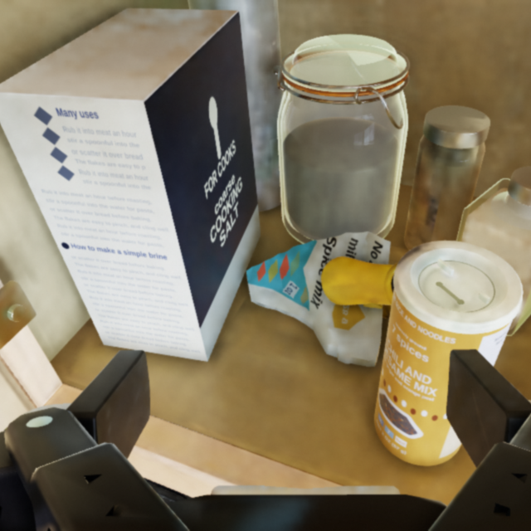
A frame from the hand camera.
Along the tool's pointing axis, how far past the tip is the salt box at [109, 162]?
A: 5 inches B: 3 inches C: 7 inches D: 2 inches
B: 3 inches
Along the tool's pointing axis, how far past the tip is the packet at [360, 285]?
A: 19 inches B: 6 inches C: 11 inches
B: 6 inches
Along the tool's pointing axis, how far past the tip is the surface at [229, 447]?
A: 3 inches B: 9 inches C: 5 inches
A: 3 inches
Along the tool's pointing axis, how far past the tip is the surface at [49, 124]?
A: 3 inches B: 2 inches
A: 3 inches
am I lined up on the salt box to within 2 inches
A: Yes B: No
B: No
Identify whether the packet is left or right of the gripper in the image.
A: left B: right
B: right
For the surface at [49, 124], what's the left/right correction for the gripper?
A: 4 inches to the right B: 4 inches to the left
B: 4 inches to the left
Tell me which way, left or right, the TCP should go for the surface at [229, 447].
A: right B: left
B: left
